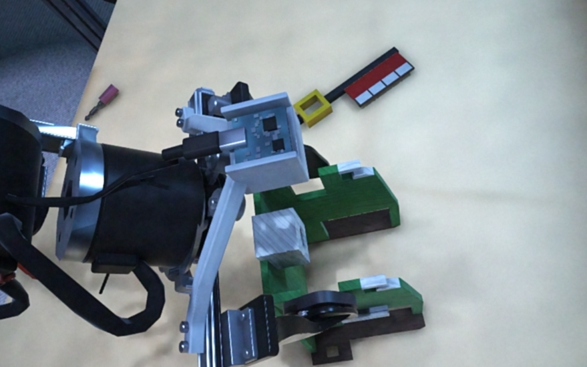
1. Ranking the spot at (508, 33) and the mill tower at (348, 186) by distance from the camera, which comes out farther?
The spot at (508, 33).
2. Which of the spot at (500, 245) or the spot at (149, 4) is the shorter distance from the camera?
The spot at (500, 245).
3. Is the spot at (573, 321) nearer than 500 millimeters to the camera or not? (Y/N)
Y.
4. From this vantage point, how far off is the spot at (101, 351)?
About 453 millimeters.
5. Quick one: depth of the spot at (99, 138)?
About 560 millimeters.
